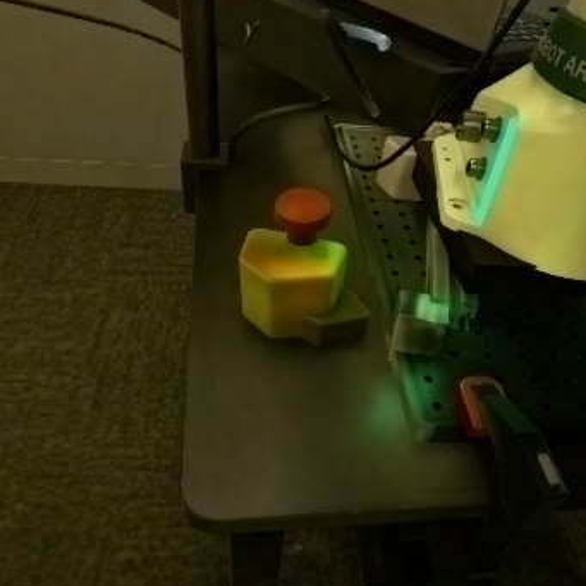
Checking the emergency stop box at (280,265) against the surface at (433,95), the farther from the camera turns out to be the surface at (433,95).
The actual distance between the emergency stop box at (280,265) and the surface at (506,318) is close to 0.19 meters.
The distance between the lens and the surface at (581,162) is 0.33 meters.
